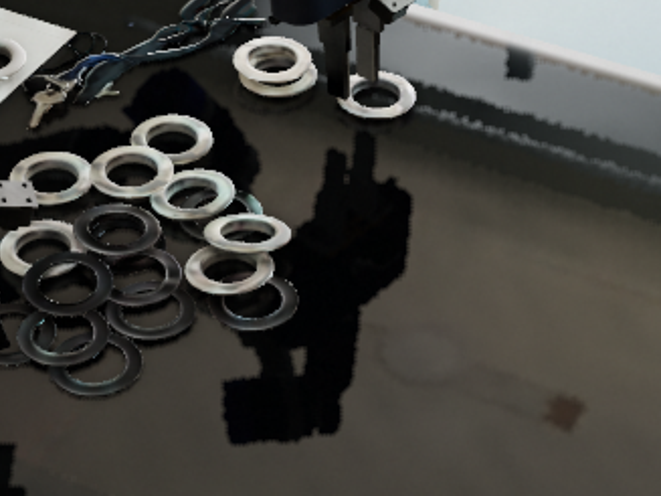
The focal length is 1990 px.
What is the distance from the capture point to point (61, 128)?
5.341 ft

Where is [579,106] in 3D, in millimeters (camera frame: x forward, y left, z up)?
(1664, -208, 118)

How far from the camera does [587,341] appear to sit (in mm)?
1444

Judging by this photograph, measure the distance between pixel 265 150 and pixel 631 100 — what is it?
315 millimetres

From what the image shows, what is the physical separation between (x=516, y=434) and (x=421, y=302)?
0.147 m

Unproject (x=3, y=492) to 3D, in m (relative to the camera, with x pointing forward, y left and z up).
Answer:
(1.321, 0.216, -0.161)

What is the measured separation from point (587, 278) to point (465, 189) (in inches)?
5.34

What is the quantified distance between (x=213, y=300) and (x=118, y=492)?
0.197 metres

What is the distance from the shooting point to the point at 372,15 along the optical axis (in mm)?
1597

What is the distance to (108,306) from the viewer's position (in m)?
1.459

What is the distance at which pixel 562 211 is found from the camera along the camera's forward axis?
155.7 cm

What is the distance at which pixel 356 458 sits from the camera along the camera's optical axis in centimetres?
135.1

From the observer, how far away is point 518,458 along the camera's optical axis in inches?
53.28

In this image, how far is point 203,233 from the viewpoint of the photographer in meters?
1.526
